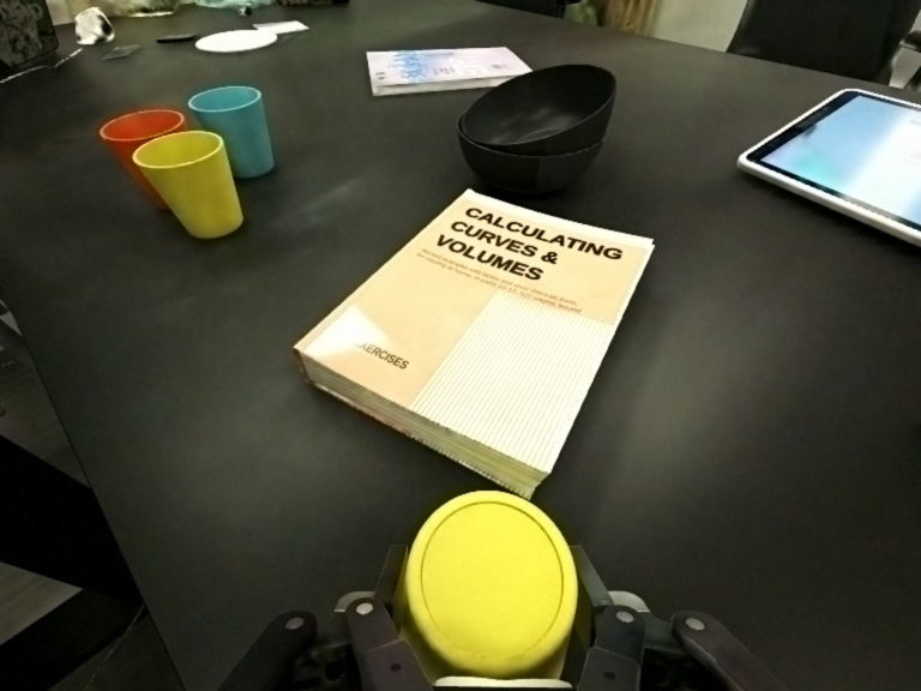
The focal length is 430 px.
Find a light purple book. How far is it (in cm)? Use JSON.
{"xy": [411, 62], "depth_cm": 79.4}
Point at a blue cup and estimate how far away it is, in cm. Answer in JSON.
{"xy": [250, 160], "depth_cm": 51.3}
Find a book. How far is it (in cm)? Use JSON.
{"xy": [471, 371], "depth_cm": 27.6}
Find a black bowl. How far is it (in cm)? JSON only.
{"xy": [587, 101], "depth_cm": 50.8}
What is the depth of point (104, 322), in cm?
36.6
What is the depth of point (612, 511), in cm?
25.6
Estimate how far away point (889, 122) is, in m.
0.484
